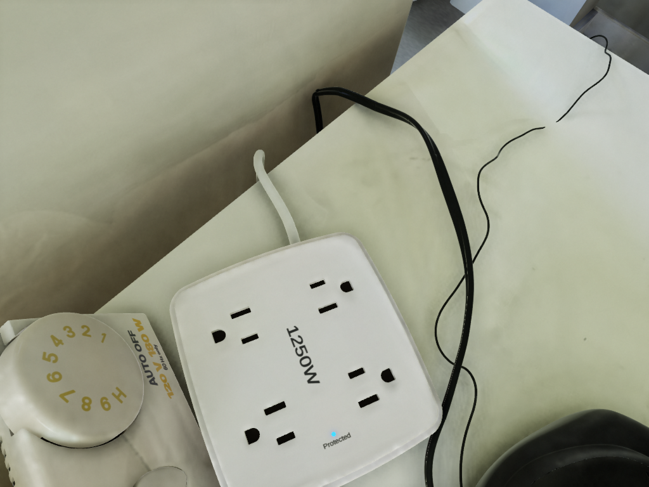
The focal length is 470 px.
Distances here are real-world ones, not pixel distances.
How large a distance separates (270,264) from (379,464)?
0.100 metres

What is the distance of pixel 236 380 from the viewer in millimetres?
201

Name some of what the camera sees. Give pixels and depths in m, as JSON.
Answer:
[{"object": "black power cord", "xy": [469, 285], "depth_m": 0.232}, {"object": "white box", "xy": [251, 332], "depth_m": 0.210}]

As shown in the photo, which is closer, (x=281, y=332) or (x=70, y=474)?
(x=70, y=474)

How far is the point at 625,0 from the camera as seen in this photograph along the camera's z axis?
125.7cm

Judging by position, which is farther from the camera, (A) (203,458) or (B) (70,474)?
(A) (203,458)

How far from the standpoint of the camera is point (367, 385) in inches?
8.03

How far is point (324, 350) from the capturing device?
20.9 cm

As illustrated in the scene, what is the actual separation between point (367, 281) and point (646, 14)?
4.790ft

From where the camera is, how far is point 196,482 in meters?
0.198

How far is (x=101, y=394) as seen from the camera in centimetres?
18.2

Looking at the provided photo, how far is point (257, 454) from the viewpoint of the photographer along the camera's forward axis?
18.9 cm

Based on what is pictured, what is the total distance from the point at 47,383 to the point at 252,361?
0.253ft

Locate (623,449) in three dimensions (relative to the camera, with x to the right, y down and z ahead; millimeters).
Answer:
(124, 85, 194)

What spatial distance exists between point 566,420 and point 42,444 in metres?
0.216

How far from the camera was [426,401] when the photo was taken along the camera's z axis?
0.203 m

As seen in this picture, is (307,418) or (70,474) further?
(307,418)

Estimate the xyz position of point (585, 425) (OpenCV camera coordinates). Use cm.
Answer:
(11.5, 8.0, 20.6)
